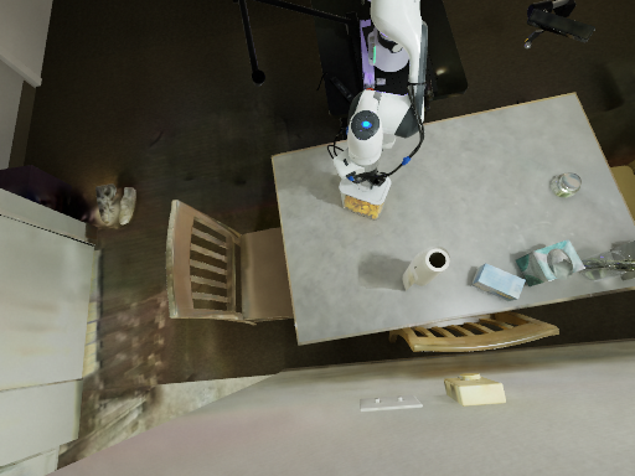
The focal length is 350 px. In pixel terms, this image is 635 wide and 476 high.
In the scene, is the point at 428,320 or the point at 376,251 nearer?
the point at 428,320

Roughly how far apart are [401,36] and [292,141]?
155.0cm

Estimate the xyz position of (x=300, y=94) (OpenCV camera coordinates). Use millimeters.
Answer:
(-115, -982, 2391)

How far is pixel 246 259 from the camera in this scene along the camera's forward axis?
164.2cm

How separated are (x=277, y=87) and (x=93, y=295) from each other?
1.82 metres

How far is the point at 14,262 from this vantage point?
5.592ft

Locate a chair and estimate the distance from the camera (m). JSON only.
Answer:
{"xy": [259, 279], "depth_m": 1.607}

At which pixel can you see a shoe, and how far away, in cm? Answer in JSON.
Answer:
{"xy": [123, 217], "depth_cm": 222.0}

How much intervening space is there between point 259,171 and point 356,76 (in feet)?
3.17

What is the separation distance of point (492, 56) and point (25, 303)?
3066 mm

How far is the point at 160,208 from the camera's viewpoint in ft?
7.49

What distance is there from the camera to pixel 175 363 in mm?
1999

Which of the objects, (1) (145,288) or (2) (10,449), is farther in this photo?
(1) (145,288)

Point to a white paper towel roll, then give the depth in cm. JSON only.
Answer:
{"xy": [430, 258], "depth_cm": 104.2}

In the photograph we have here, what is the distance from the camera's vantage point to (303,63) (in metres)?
2.46

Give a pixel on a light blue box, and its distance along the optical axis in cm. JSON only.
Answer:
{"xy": [497, 282], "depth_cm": 111.2}

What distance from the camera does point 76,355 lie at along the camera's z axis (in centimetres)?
200.4

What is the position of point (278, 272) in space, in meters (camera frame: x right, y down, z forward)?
(-0.180, 0.157, 1.606)

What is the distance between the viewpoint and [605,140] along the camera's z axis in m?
2.04

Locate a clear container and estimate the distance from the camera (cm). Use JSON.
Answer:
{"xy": [370, 208], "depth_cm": 119.9}

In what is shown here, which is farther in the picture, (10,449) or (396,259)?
(10,449)

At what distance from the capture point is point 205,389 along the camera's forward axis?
1940 millimetres
